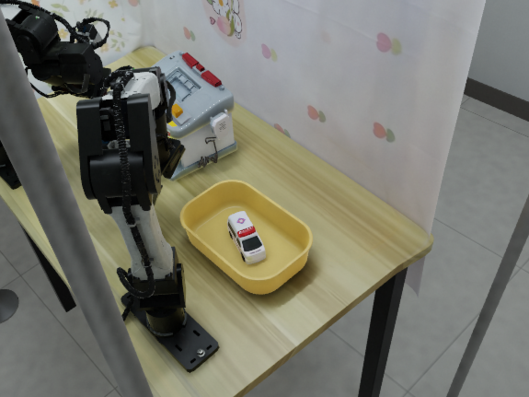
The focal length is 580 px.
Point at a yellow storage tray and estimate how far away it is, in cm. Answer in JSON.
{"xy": [261, 278], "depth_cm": 98.5}
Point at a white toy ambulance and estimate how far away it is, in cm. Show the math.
Pixel: (257, 251)
Opposite edges: (233, 213), (257, 261)
Apparent size = √((257 - 233)² + (261 - 213)²) = 54 px
Real size ≈ 10.3 cm
Depth = focal length × real size / apparent size = 580 × 10.3 / 54 = 110.6 cm
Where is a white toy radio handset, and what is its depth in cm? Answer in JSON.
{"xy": [216, 122], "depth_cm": 118.0}
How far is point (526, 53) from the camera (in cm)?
221.3
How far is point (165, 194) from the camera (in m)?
1.24
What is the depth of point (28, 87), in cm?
27.5
